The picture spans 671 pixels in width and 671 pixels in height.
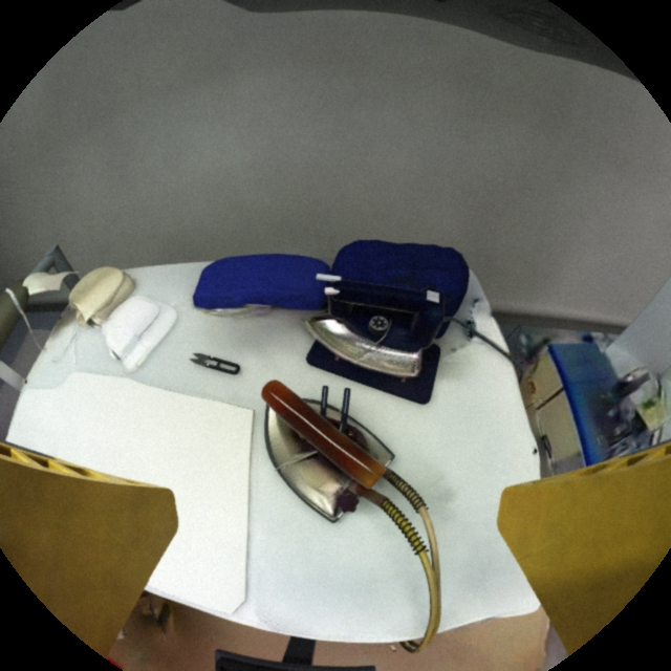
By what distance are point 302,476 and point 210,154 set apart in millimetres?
1023

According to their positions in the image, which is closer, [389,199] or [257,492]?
[257,492]

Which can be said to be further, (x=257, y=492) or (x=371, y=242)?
(x=371, y=242)

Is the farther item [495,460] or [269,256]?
[269,256]

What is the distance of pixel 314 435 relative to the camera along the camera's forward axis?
264 millimetres

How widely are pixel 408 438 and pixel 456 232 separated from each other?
93.8 cm

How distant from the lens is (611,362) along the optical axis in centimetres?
53.9

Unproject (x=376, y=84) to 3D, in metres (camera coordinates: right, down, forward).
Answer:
(0.125, -0.756, 0.571)

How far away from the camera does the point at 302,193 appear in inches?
35.67

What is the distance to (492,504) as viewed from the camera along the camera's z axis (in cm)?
29.5

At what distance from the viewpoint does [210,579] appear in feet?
0.748

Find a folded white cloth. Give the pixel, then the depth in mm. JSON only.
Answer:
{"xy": [134, 324], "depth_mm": 465}

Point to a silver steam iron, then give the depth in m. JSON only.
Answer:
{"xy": [317, 430], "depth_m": 0.265}

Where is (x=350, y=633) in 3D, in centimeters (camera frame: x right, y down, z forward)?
(1.9, 37.4, 19.5)

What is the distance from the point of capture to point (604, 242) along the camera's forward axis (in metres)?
0.861

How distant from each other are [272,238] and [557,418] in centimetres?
118.5

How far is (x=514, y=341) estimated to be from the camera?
4.501ft

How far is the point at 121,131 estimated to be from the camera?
0.603 m

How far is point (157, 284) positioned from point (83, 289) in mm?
223
